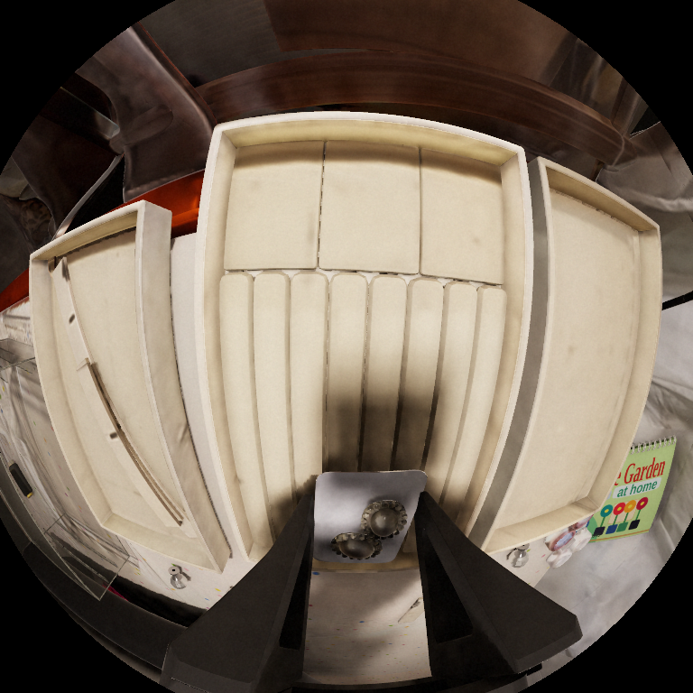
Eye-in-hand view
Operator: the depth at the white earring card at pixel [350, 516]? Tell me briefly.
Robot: The distance from the camera to the white earring card at pixel [350, 516] is 9.1 centimeters.
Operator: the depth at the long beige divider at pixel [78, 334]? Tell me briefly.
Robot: The distance from the camera to the long beige divider at pixel [78, 334] is 10.4 centimeters.
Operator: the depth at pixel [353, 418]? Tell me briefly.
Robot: The distance from the camera to pixel [353, 418] is 10.5 centimeters.
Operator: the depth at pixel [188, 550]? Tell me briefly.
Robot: The distance from the camera to pixel [188, 550] is 13.1 centimeters.
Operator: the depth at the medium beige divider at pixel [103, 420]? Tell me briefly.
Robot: The distance from the camera to the medium beige divider at pixel [103, 420] is 10.8 centimeters.
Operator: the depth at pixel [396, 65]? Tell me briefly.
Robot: The distance from the camera to pixel [396, 65] is 9.2 centimeters.
